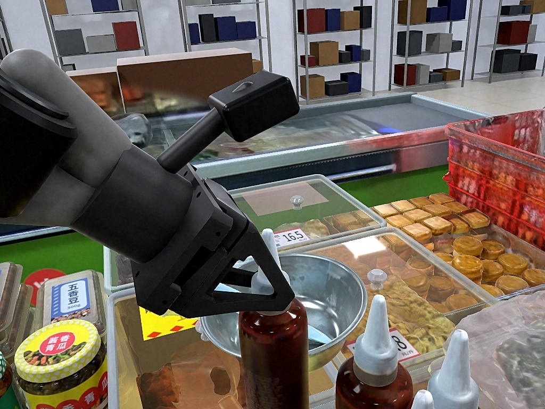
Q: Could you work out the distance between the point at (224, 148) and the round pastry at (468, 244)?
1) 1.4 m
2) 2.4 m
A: 1) 1.4 m
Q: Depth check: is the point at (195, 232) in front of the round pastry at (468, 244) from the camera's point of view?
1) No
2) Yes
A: 2) Yes
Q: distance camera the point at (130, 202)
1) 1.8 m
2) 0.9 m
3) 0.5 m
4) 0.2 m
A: 4) 0.2 m
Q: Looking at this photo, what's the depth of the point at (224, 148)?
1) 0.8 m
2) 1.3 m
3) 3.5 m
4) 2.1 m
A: 4) 2.1 m
